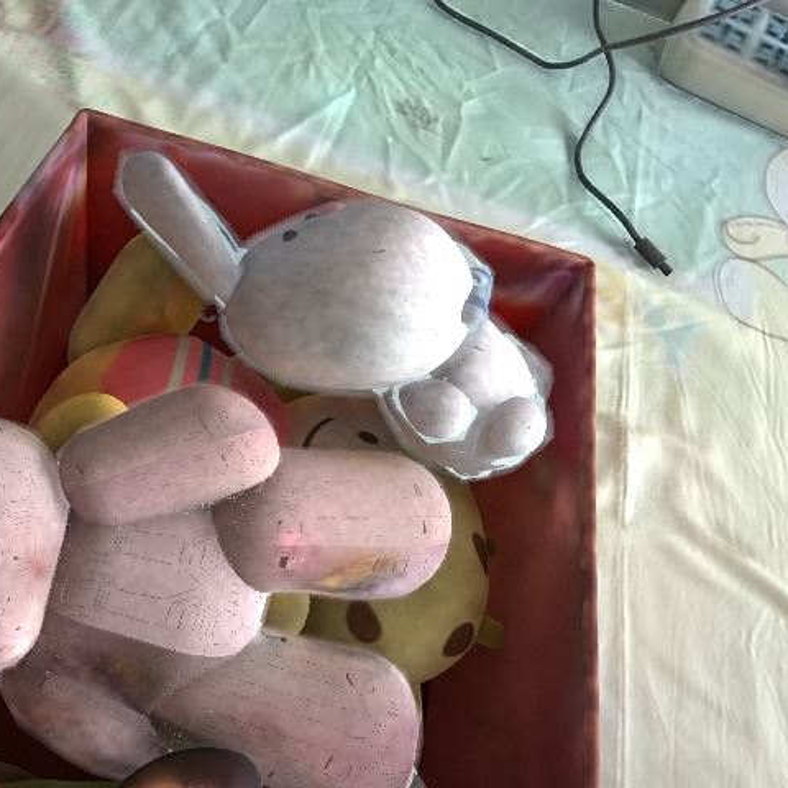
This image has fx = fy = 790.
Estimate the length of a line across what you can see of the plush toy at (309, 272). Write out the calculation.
Real size ≈ 14.5 cm
Opposite edges: (116, 166), (547, 402)
Size in the image = √((547 - 116)² + (402 - 166)²) = 491 px
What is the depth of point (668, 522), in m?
0.38
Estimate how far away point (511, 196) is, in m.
0.48
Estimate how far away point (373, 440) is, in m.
0.27
